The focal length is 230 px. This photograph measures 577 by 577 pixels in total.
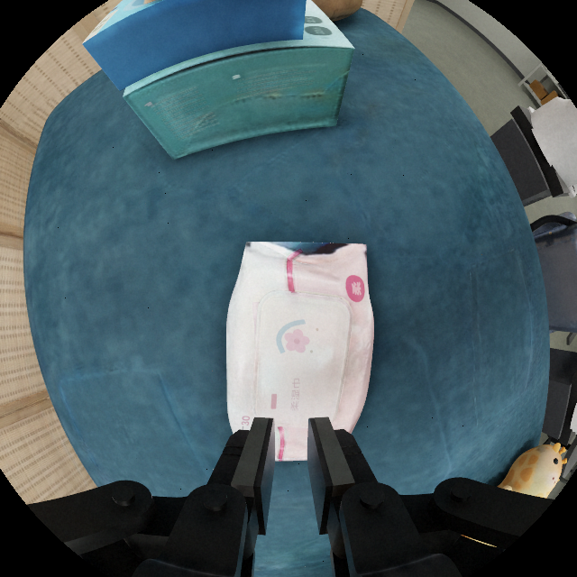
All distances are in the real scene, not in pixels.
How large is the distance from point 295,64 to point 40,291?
1.221 ft

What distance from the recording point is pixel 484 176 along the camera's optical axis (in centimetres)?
18.5

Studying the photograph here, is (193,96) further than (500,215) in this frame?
No

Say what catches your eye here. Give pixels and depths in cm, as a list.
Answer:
- teal box (182, 94): 11.3 cm

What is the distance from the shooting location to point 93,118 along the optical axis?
0.631 feet

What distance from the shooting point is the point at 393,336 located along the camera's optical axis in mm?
178

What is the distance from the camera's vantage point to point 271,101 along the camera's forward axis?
5.63 inches

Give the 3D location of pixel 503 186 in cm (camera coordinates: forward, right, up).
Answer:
(18.5, 26.9, 12.8)

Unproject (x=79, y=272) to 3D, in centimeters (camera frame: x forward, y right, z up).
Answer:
(18.2, -22.6, 1.7)

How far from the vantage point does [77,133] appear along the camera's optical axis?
0.629ft

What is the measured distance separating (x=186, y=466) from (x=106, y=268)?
0.704ft

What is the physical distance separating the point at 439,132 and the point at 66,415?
22.88 inches

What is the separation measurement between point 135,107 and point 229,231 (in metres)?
0.129

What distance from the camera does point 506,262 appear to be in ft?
0.592

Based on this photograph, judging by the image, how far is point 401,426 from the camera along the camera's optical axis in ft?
0.573

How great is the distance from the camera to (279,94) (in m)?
0.136

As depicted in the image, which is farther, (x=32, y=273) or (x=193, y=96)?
(x=32, y=273)
